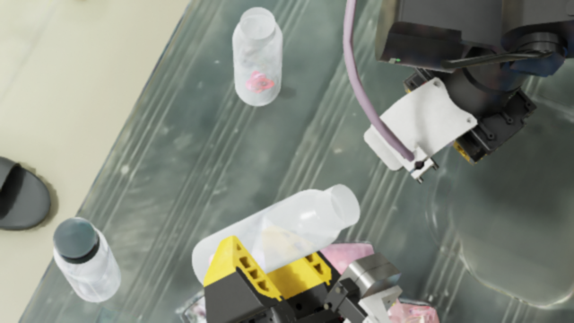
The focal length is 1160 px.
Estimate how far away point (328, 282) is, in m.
0.89
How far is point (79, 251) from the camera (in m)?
0.94
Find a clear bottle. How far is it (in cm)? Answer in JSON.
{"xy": [309, 223], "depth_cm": 83.1}
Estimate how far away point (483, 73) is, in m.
0.88
